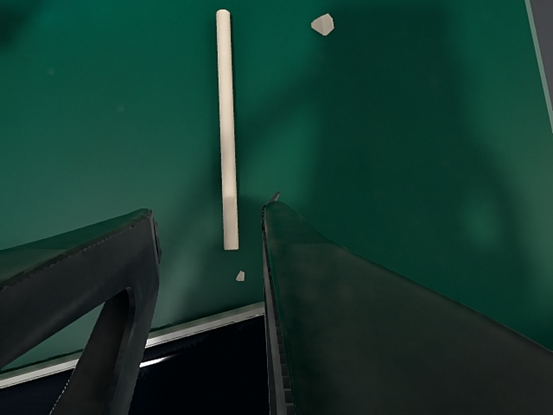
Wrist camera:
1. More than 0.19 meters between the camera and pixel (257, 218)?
No.
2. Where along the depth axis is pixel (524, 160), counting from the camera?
Roughly 0.143 meters.
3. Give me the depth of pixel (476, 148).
Roughly 0.142 meters.
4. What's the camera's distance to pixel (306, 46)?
Roughly 0.144 meters.
